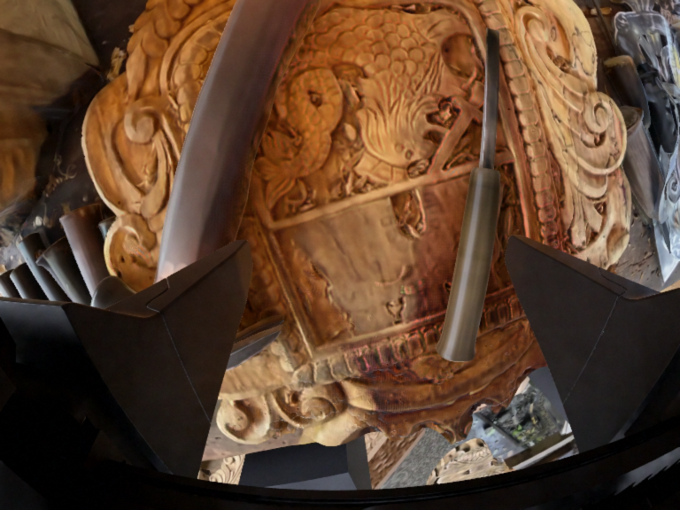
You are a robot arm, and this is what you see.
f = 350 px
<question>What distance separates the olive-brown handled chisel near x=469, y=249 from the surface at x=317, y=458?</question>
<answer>32.3 centimetres</answer>
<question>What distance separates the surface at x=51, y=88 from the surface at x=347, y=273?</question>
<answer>25.8 centimetres</answer>
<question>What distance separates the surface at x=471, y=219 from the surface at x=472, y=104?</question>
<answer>7.0 centimetres</answer>
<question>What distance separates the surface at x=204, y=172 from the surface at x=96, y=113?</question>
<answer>10.4 centimetres</answer>
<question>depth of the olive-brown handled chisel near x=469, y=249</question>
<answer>18.7 centimetres</answer>
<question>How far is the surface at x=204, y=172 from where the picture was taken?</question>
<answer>16.5 centimetres</answer>
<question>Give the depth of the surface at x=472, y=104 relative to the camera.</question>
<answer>18.4 centimetres</answer>
